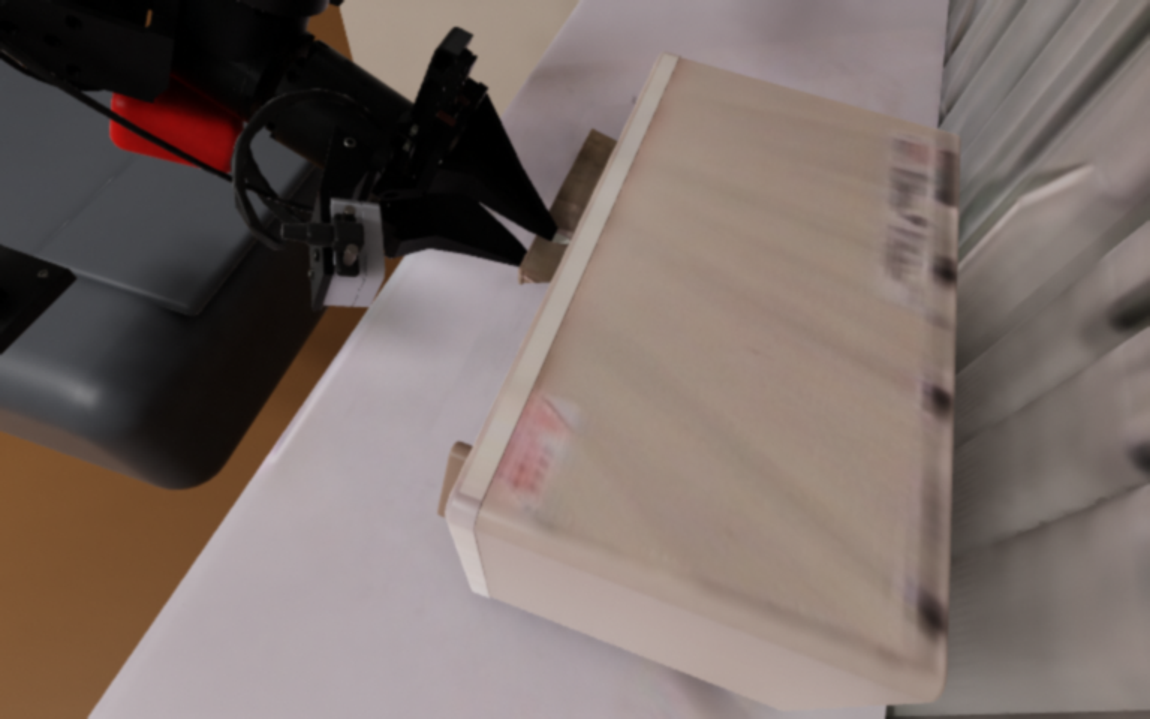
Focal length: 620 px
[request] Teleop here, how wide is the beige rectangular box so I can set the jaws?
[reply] approximately 21.0cm
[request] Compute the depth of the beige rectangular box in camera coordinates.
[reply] approximately 29.4cm
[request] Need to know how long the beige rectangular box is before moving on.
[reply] approximately 36.7cm
